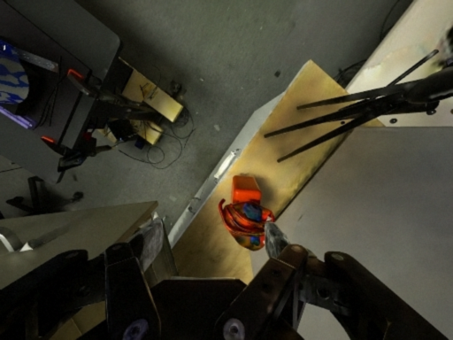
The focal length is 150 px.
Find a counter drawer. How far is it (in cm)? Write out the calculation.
Pixel: (222, 168)
Opposite edges: (214, 181), (237, 148)
Apparent span = sqrt((237 - 214)^2 + (181 - 148)^2) = 40 px
Physical span: about 12.9 cm
Distance = focal length * physical span / apparent span = 150 * 12.9 / 40 = 48.4 cm
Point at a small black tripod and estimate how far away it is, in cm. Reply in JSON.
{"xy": [421, 91], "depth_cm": 12.0}
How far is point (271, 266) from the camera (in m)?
0.062
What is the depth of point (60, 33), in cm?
44.3
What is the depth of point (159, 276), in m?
0.262
